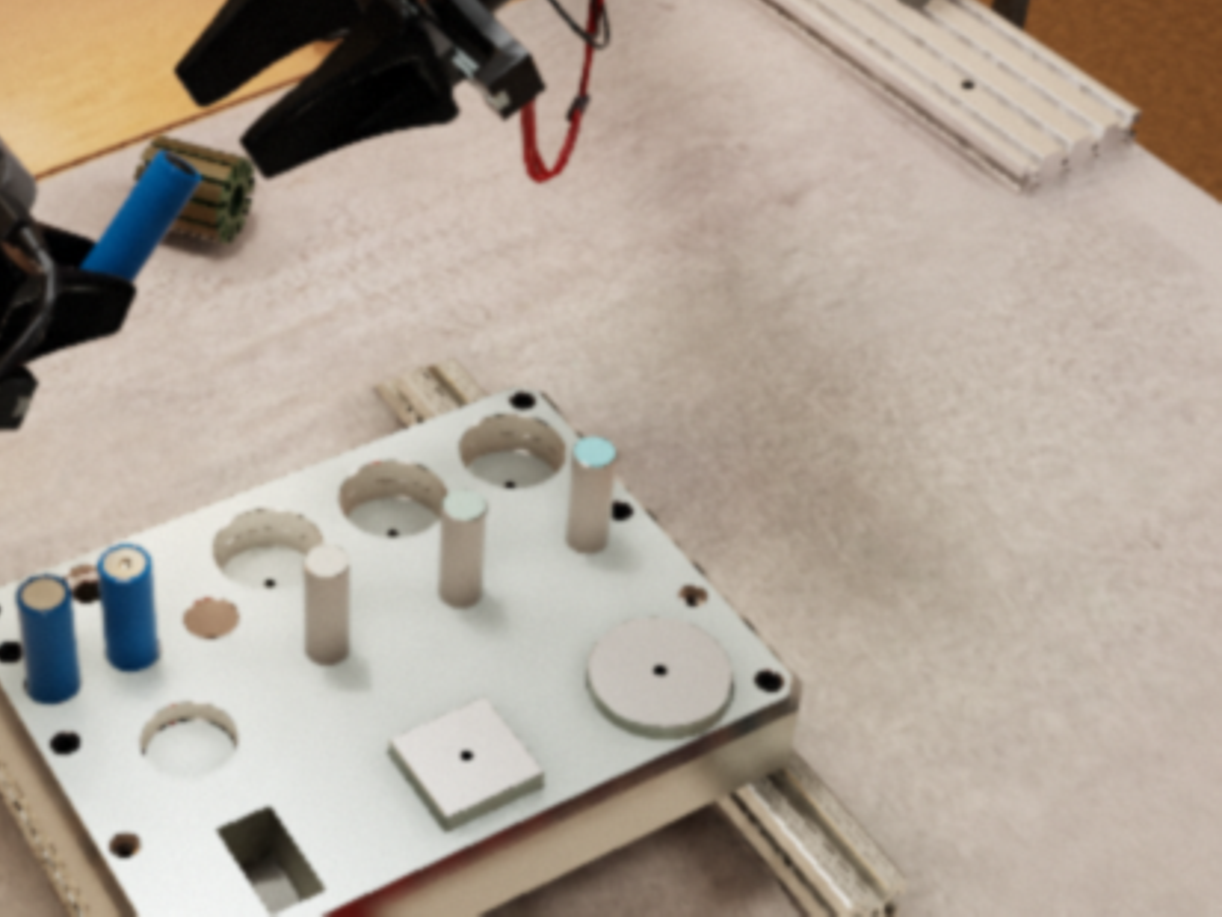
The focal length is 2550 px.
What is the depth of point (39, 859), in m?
0.894
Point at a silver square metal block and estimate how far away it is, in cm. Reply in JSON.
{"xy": [463, 779], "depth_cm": 84.1}
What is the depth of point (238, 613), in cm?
90.2
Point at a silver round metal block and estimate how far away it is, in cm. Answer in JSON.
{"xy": [631, 670], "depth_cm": 88.1}
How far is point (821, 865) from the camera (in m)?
0.876
